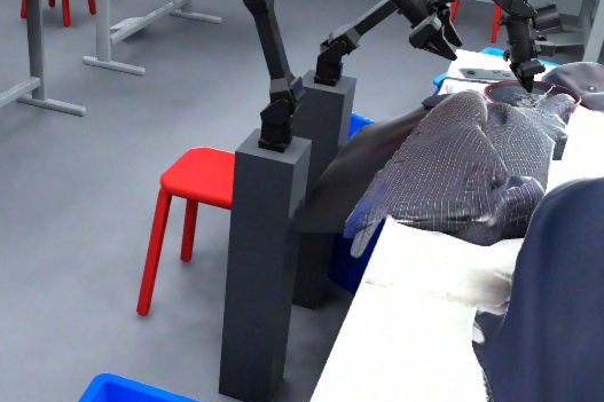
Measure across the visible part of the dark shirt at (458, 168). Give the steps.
True size ≈ 52.0 cm
Opposite edges: (317, 181), (552, 161)
Size in pixels = √((552 − 317)² + (181 − 161)²) = 236 px
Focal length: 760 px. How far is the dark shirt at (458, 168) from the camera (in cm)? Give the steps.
Distance = focal length × true size / size in pixels = 760 × 52.0 / 236 = 167.5 cm
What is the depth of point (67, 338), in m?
2.22
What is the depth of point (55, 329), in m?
2.25
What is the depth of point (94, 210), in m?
2.85
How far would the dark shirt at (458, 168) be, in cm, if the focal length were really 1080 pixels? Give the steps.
Distance = focal length × true size / size in pixels = 1080 × 52.0 / 236 = 238.0 cm
